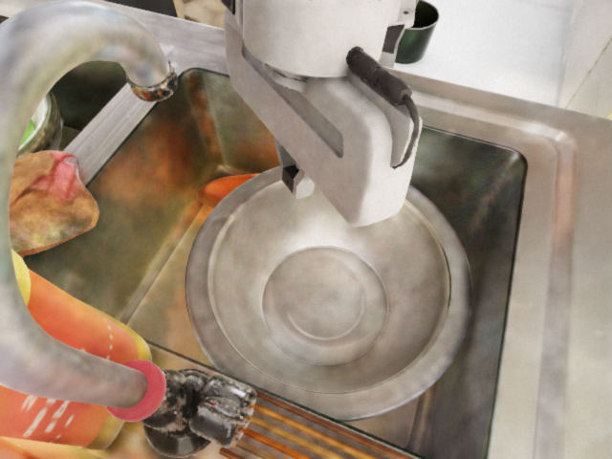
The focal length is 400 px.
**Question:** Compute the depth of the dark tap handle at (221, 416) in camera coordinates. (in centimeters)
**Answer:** 20.9 cm

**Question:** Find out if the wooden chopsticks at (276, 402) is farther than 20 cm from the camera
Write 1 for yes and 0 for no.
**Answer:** 1

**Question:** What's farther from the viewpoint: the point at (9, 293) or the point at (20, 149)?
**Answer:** The point at (20, 149)

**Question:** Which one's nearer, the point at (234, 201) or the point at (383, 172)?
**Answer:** The point at (383, 172)

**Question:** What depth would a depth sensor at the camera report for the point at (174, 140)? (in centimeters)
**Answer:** 50.8 cm

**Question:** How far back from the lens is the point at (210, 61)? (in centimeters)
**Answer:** 49.6 cm

